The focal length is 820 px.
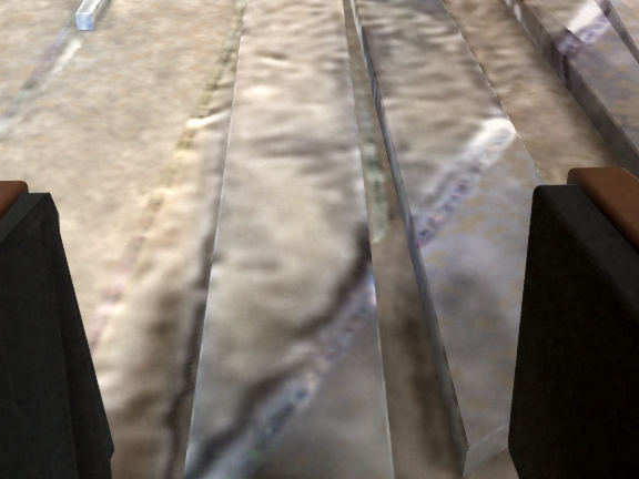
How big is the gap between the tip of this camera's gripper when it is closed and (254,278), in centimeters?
6.1

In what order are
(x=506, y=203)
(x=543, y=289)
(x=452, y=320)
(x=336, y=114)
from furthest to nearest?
(x=336, y=114) > (x=506, y=203) > (x=452, y=320) > (x=543, y=289)

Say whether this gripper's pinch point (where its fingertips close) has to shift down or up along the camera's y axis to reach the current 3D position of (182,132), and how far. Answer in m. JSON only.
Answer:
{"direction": "up", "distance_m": 0.030}

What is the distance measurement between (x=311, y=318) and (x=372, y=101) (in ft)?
0.259

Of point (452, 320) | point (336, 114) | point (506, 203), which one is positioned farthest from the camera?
point (336, 114)

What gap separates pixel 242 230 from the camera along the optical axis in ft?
0.452

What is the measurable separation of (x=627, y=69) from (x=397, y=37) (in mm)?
54

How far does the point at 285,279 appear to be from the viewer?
0.128m

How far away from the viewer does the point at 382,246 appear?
0.145 m

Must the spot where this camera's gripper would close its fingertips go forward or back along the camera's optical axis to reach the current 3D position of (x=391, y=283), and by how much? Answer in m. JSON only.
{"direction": "forward", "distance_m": 0.069}

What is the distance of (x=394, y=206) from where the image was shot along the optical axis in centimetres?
15.4

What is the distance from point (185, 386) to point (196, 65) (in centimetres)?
10.3

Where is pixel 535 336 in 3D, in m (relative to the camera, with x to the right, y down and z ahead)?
(0.017, 0.007, 0.063)

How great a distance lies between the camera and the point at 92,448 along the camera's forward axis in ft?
0.224

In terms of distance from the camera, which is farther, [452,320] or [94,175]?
[94,175]

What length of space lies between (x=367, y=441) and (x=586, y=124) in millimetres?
104

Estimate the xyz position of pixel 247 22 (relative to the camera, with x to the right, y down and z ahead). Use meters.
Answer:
(-0.018, -0.054, 0.204)

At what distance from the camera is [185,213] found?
0.152m

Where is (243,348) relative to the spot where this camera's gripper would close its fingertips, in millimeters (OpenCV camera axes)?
(-9, 8, 49)

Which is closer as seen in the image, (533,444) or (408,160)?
(533,444)

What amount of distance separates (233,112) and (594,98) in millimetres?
78

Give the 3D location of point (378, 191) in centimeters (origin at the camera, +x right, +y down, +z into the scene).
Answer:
(1.2, -0.9, 15.8)

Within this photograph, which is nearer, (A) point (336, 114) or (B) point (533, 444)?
(B) point (533, 444)

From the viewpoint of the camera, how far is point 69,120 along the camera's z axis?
0.178m

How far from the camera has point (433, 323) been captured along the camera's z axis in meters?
0.123

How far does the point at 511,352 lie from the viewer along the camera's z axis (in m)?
0.116
